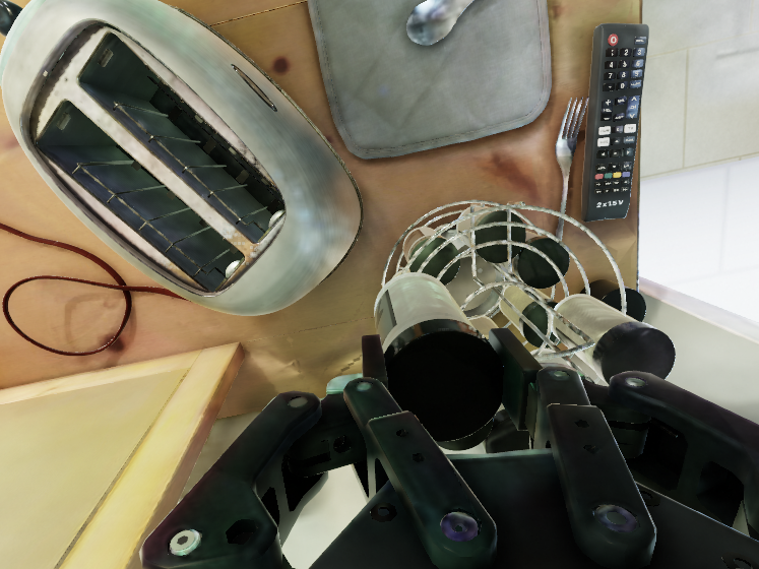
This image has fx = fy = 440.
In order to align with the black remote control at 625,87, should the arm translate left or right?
right
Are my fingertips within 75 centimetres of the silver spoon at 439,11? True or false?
True
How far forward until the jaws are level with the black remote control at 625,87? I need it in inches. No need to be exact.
12
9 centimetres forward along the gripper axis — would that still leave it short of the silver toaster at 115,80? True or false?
True
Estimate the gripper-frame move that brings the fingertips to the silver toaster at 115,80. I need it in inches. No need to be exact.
left 8, up 5, forward 8
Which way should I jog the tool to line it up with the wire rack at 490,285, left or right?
right
